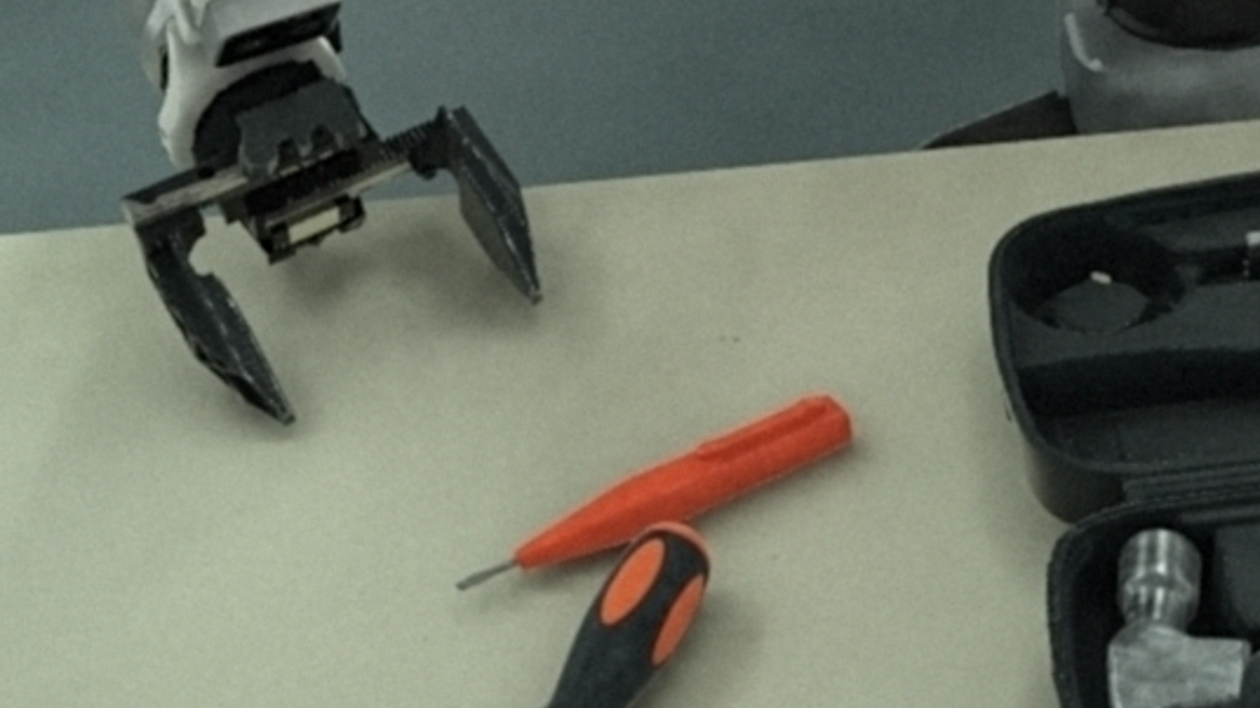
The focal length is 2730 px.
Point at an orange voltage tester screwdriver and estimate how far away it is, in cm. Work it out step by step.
Position in the image: (729, 476)
Edges: (458, 589), (845, 410)
Size in pixels = √((845 - 458)² + (589 - 410)²) = 426 px
Real size ≈ 12.4 cm
Distance from the camera = focal length · real size / size in pixels = 2730 · 12.4 / 426 = 79.5 cm
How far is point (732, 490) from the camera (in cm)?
78.7
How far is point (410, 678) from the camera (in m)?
0.740
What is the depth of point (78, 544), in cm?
80.7
